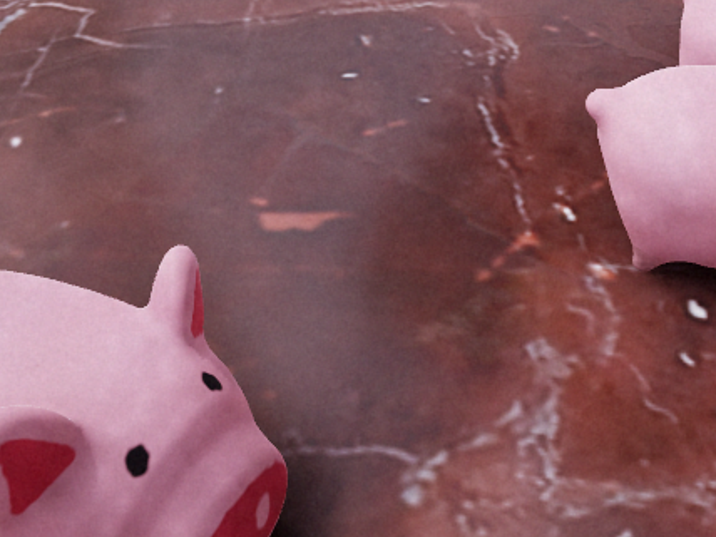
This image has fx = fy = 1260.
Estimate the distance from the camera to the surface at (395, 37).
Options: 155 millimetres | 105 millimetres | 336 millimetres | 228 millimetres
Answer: 228 millimetres
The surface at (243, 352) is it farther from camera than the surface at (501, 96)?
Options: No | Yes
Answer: No
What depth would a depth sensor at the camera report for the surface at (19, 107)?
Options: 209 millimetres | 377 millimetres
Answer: 209 millimetres
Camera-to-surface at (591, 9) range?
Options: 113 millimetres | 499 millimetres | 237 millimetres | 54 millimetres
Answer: 237 millimetres
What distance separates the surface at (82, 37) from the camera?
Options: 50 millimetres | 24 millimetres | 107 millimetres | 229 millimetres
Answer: 229 millimetres
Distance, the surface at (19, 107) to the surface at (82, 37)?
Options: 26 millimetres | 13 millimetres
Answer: 26 millimetres
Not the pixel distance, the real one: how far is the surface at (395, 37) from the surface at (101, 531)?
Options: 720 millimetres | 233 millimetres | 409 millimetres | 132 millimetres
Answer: 132 millimetres
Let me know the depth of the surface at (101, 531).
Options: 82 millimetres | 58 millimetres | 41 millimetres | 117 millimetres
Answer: 117 millimetres
